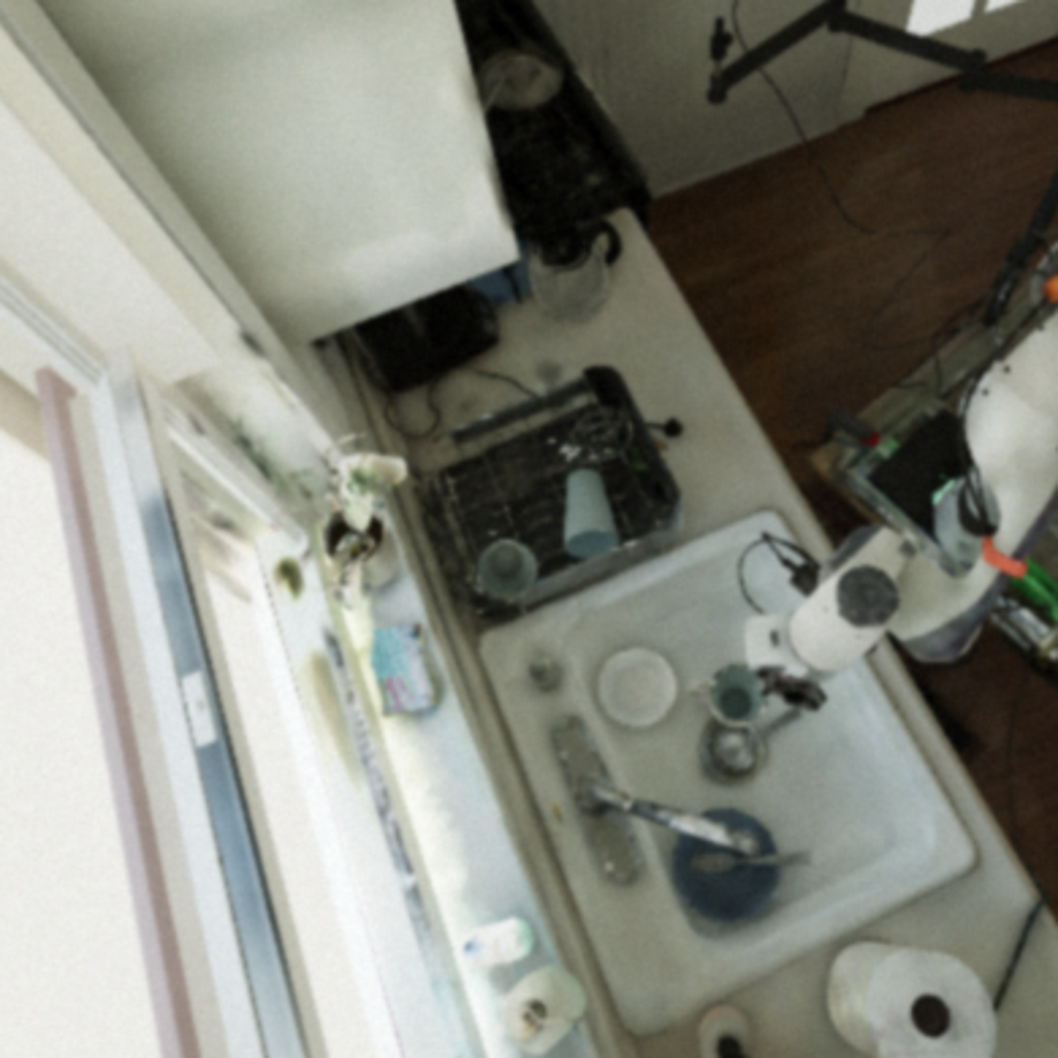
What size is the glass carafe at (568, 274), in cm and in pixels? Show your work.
Physical size ~ 17.9 cm
Edges: (554, 316), (587, 222)
Size in pixels = sqrt((587 - 554)**2 + (316 - 222)**2) = 100 px
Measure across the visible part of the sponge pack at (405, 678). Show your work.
Physical size ~ 13.8 cm
Edges: (392, 616), (413, 716)
Size in pixels = sqrt((413 - 392)**2 + (716 - 616)**2) = 102 px
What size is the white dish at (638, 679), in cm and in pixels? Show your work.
Physical size ~ 13.7 cm
Edges: (636, 648), (636, 727)
Size in pixels = 727 - 648 = 79 px
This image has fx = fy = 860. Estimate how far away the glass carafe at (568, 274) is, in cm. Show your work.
Distance from the camera = focal length * physical size / size in pixels = 860 * 17.9 / 100 = 153.9 cm
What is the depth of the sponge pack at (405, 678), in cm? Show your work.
Distance from the camera = focal length * physical size / size in pixels = 860 * 13.8 / 102 = 116.4 cm
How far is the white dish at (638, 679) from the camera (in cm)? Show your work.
Distance from the camera = focal length * physical size / size in pixels = 860 * 13.7 / 79 = 149.1 cm
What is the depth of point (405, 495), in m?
1.436
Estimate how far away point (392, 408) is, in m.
1.609
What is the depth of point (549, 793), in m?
1.296
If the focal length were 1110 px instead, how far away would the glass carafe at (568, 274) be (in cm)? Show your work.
Distance from the camera = focal length * physical size / size in pixels = 1110 * 17.9 / 100 = 198.7 cm
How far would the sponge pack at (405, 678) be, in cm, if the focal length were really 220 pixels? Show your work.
Distance from the camera = focal length * physical size / size in pixels = 220 * 13.8 / 102 = 29.8 cm
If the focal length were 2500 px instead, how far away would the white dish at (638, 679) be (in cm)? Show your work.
Distance from the camera = focal length * physical size / size in pixels = 2500 * 13.7 / 79 = 433.5 cm
